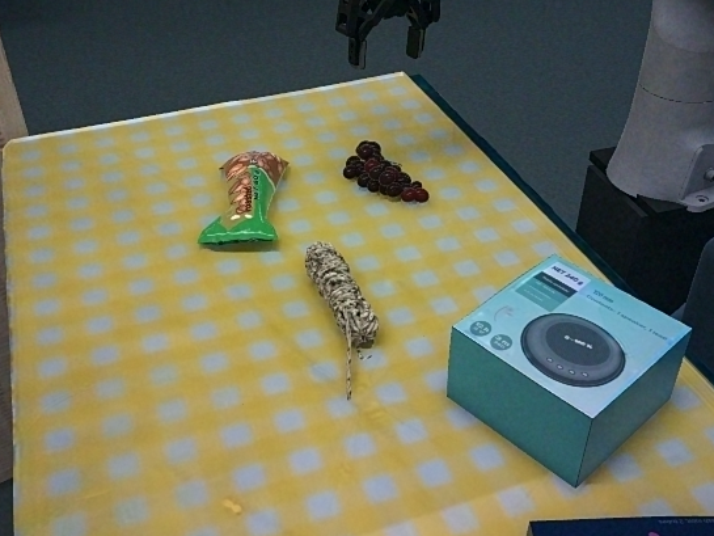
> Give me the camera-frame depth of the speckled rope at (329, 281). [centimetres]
92.7 cm from the camera.
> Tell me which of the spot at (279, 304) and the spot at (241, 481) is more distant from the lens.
It's the spot at (279, 304).
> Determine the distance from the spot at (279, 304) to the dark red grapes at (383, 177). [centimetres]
It comes to 25.8 cm.
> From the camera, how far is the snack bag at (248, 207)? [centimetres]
Looks like 105.4 cm.
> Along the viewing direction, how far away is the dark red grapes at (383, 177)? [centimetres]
It's 110.7 cm away.
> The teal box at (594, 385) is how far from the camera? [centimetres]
Roughly 71.5 cm from the viewpoint.
